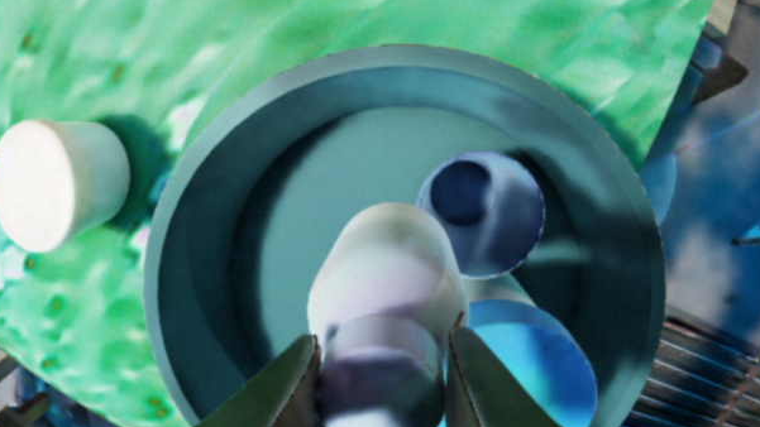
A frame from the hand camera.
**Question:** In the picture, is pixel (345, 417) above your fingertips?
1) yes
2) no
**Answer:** 2

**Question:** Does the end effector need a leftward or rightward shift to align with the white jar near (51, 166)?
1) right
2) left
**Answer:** 2

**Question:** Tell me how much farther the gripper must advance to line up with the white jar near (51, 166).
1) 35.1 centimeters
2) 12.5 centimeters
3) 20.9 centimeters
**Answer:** 2

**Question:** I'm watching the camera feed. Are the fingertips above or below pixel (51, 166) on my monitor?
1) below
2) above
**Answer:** 1

